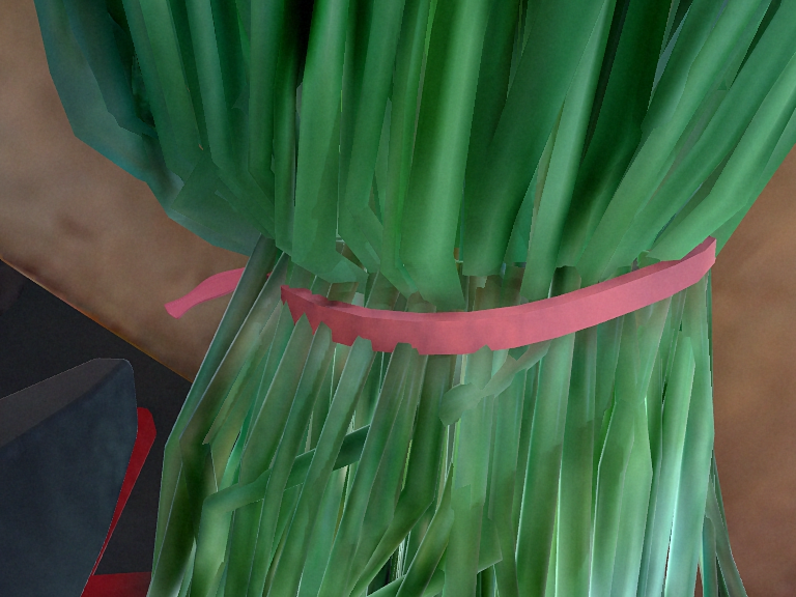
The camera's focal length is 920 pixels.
[INFO] the spot at pixel (x=76, y=35) left-right relation to gripper: left
[INFO] hand lateral shift for the spot at pixel (x=287, y=69) (cm; count left as positive): 2.4
[INFO] L/R of the spot at pixel (x=106, y=83) w.r.t. gripper: left
[INFO] the spot at pixel (x=106, y=83) distance along gripper axis (cm): 2.8
[INFO] the spot at pixel (x=287, y=69) depth along approach from the gripper tips (cm): 0.7
